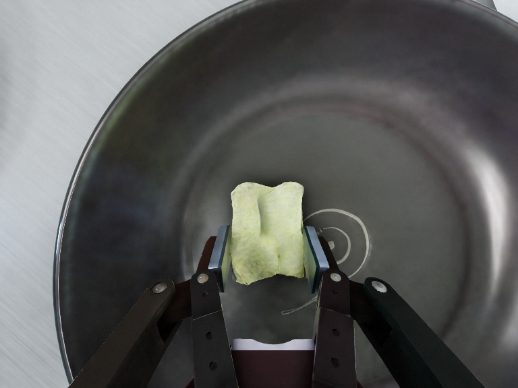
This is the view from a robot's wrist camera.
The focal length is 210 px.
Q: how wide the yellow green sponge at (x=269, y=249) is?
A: approx. 4.6 cm
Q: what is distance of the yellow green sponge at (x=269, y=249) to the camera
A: approx. 13.6 cm
